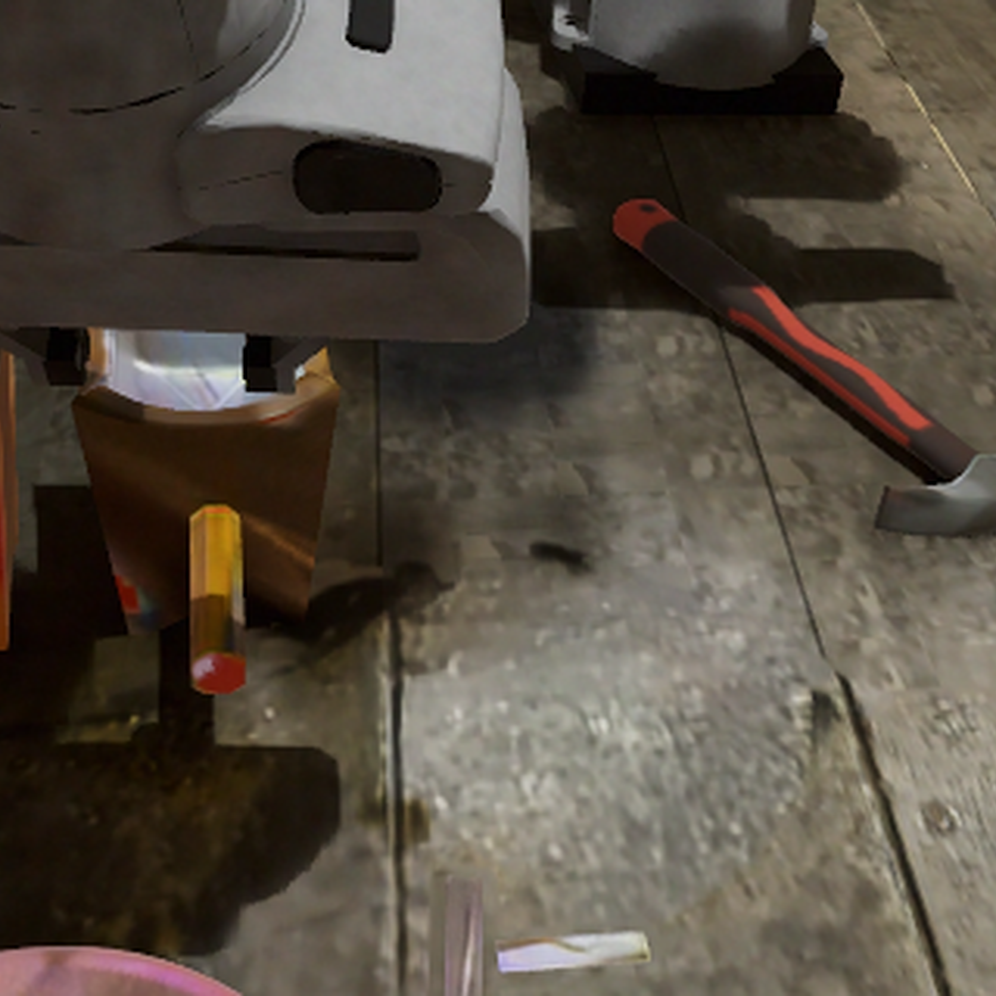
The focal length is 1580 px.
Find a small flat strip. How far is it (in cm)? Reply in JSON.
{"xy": [620, 947], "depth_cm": 51.9}
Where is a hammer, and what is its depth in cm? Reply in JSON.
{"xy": [972, 496], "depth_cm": 68.7}
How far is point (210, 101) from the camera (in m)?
0.307
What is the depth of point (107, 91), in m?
0.292
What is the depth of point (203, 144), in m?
0.311
